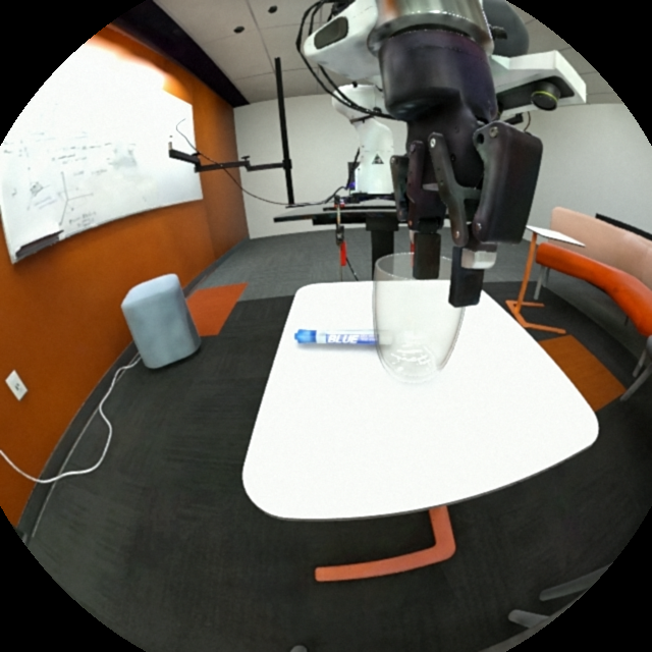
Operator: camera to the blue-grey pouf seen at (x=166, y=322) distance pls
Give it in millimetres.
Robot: ~1213 millimeters
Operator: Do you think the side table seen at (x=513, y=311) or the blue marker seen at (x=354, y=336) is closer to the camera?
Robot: The blue marker
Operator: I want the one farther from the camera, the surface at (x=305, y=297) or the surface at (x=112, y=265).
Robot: The surface at (x=112, y=265)
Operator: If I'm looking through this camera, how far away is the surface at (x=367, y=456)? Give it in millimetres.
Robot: ~181 millimeters
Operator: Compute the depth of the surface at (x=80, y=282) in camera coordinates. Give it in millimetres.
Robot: ~961 millimeters
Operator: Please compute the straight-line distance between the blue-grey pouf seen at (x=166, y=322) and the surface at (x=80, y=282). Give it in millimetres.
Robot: ~612 millimeters
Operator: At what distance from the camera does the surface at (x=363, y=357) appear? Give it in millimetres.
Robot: ~292 millimeters
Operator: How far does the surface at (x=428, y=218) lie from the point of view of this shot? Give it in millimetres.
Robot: ~171 millimeters
